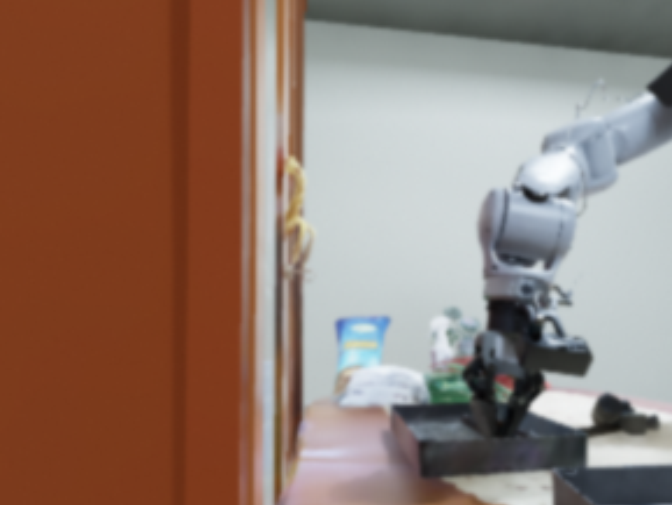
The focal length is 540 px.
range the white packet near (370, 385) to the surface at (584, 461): 56 cm
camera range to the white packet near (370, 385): 99 cm
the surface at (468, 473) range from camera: 46 cm
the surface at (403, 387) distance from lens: 98 cm
